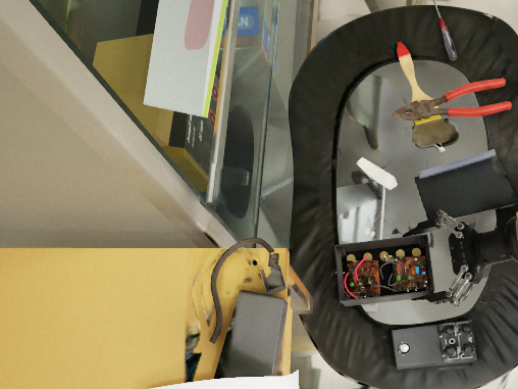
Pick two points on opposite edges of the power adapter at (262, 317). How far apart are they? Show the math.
Physical size ≈ 6.6 cm
Edge pixels: (232, 313), (285, 321)
Size in pixels = √((285 - 232)² + (321 - 313)²) = 54 px
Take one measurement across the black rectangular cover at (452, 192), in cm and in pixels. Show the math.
Physical size ≈ 14.3 cm
Edge pixels: (422, 202), (507, 176)
Size in pixels = √((507 - 422)² + (202 - 176)²) = 89 px
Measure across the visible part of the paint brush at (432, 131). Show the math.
Physical size ≈ 7.4 cm
Edge pixels: (412, 132), (457, 130)
Size in pixels = √((457 - 412)² + (132 - 130)²) = 45 px
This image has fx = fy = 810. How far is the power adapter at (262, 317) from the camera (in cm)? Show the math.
Depth = focal length × physical size / size in pixels = 810 × 6.6 / 54 = 99.0 cm
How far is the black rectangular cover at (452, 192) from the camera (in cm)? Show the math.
Depth = focal length × physical size / size in pixels = 810 × 14.3 / 89 = 130.1 cm
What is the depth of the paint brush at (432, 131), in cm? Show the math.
Depth = focal length × physical size / size in pixels = 810 × 7.4 / 45 = 133.2 cm
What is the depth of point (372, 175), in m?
1.35
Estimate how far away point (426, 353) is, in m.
1.23
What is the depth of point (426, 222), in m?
1.25
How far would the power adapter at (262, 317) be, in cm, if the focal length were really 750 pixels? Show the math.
Depth = focal length × physical size / size in pixels = 750 × 6.6 / 54 = 91.7 cm
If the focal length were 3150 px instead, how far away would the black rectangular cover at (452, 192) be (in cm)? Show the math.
Depth = focal length × physical size / size in pixels = 3150 × 14.3 / 89 = 506.1 cm
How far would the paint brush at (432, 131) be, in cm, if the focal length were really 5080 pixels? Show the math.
Depth = focal length × physical size / size in pixels = 5080 × 7.4 / 45 = 835.4 cm
